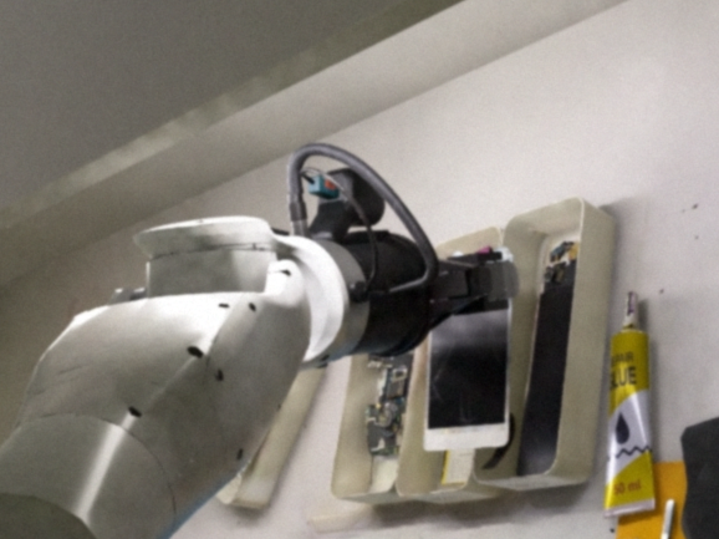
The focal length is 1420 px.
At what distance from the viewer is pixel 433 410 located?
1.003 meters

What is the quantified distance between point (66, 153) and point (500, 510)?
41.9 cm

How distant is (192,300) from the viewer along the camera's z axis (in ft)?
2.352

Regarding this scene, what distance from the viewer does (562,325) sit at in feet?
3.414

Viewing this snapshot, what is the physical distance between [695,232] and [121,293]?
39.9 centimetres

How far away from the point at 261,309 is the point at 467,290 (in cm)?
19.7

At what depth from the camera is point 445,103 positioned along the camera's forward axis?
128.4cm

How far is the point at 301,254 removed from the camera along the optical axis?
2.751 ft

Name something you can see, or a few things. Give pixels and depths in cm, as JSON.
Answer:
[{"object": "phone screen", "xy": [474, 344], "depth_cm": 99.4}, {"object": "yellow glue tube", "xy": [621, 464], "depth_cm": 93.3}]

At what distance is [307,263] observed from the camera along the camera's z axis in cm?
83.8

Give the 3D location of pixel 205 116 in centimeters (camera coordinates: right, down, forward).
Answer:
(-7.5, -7.6, 71.2)

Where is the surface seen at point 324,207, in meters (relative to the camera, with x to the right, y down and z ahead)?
(-0.022, -0.039, 0.904)

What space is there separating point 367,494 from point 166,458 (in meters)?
0.504

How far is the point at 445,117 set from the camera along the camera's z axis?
1276 millimetres

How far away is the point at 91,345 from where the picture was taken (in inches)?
26.97
